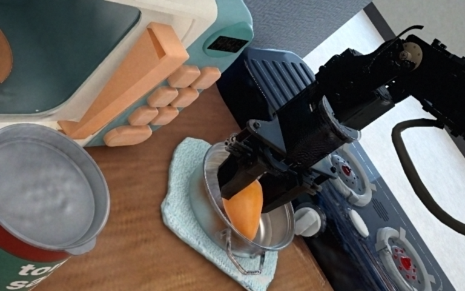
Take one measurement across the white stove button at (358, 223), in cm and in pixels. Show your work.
True span ≈ 2.9 cm
Edges: (350, 210), (367, 236)
Span in pixels = √((367 - 350)² + (236 - 210)²) = 31 px
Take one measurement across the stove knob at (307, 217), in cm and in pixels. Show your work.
True span ≈ 2.8 cm
Edges: (307, 207), (308, 236)
Span in pixels = √((308 - 307)² + (236 - 207)²) = 29 px
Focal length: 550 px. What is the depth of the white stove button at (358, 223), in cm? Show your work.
Distance = focal length · true span / span in pixels = 550 · 2.9 / 31 = 51.5 cm
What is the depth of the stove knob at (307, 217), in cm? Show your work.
Distance = focal length · true span / span in pixels = 550 · 2.8 / 29 = 53.1 cm
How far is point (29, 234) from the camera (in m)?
0.238
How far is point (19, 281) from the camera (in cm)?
25.3
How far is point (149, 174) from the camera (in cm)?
43.4
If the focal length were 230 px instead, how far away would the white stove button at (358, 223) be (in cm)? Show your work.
Distance = focal length · true span / span in pixels = 230 · 2.9 / 31 = 21.5 cm
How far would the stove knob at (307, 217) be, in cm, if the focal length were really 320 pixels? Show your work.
Distance = focal length · true span / span in pixels = 320 · 2.8 / 29 = 30.9 cm
